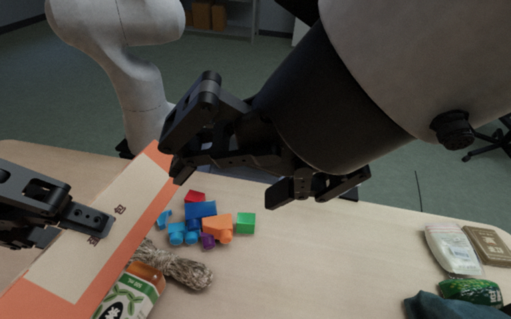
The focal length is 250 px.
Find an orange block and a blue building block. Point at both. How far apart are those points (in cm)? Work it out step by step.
Orange block: at (215, 222), depth ≈ 52.2 cm
Blue building block: at (192, 210), depth ≈ 54.2 cm
Difference in the image plane ≈ 5.7 cm
Depth difference = 54.2 − 52.2 = 2.0 cm
Distance = √(difference in the image plane² + depth difference²) = √(5.7² + 2.0²) = 6.0 cm
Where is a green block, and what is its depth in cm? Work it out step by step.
Position in the image: (243, 222)
Opposite edges: (245, 233), (246, 212)
Size in the image = √((246 − 245)² + (233 − 212)²) = 21 px
Actual size ≈ 4.7 cm
Distance from the camera = focal length × actual size / size in the image = 250 × 4.7 / 21 = 56.0 cm
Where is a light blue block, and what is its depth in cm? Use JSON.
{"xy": [164, 218], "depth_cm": 54.9}
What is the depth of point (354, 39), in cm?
8.6
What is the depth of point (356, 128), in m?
0.11
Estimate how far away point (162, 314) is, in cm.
43.1
